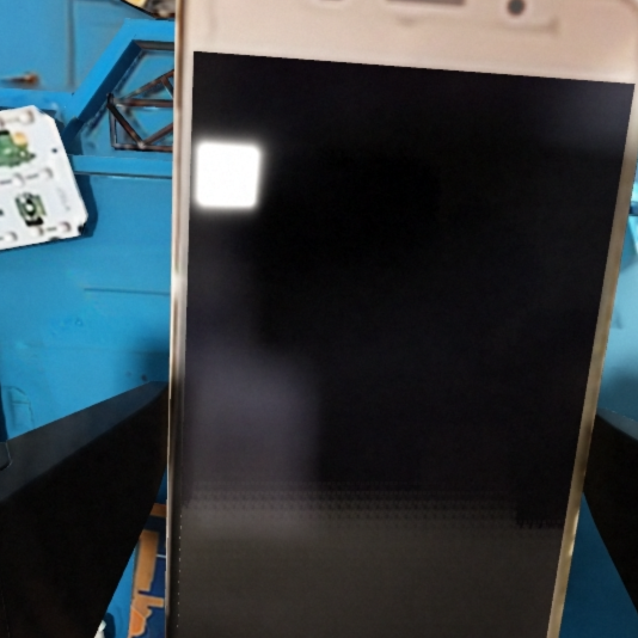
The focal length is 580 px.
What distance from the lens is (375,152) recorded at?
9.4 centimetres

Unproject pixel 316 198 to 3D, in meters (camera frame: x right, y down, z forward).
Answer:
(0.000, -0.019, 0.095)

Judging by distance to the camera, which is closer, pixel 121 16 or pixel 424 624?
pixel 424 624

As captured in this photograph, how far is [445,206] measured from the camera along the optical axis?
9.5 cm

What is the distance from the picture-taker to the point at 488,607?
4.14 inches

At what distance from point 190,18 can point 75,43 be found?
0.109m

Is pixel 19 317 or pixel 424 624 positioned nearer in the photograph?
pixel 424 624

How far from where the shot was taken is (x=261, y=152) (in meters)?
0.095

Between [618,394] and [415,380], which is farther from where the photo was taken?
[618,394]

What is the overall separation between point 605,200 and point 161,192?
0.133 metres

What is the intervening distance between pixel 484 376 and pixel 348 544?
0.127 ft

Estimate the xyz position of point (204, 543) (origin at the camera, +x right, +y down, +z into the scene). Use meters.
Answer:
(-0.020, 0.040, 0.104)

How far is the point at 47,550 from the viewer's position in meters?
0.068

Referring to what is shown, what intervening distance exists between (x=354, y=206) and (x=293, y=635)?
78 mm

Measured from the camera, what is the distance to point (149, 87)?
0.180 metres

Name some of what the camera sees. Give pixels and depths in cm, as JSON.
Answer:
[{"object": "rose-gold phone", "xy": [409, 280], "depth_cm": 9.7}]

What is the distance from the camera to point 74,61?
181 mm

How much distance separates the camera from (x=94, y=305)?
191 mm
